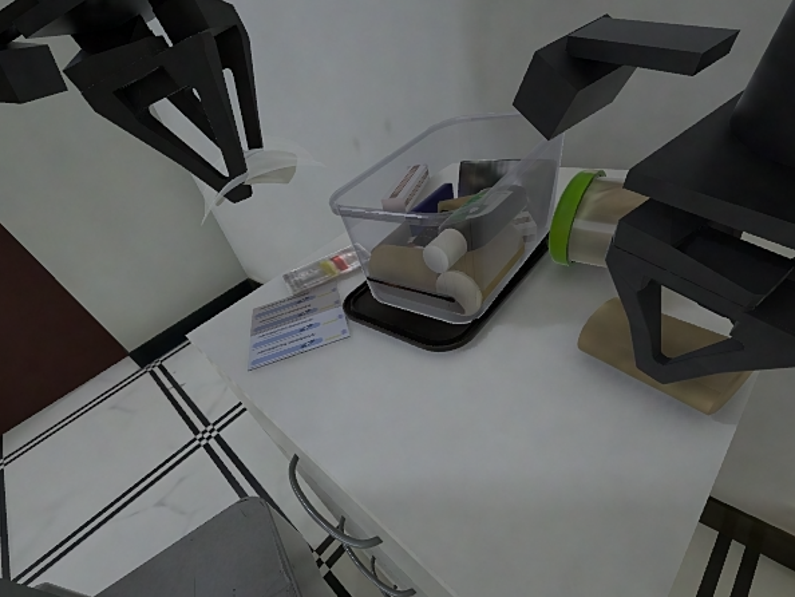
1. Would the clear plastic kit box @ (445, 253) go between two walls 30 cm apart? Answer yes or no.
Yes.
2. Find the distance between the clear flat packet @ (343, 264) and the camera.
The clear flat packet @ (343, 264) sits 38 cm from the camera.
3. What's farther from the viewpoint: the clear plastic kit box @ (445, 253) or the black case lid @ (376, 312)?
As for the clear plastic kit box @ (445, 253) and the black case lid @ (376, 312), the farther away is the black case lid.
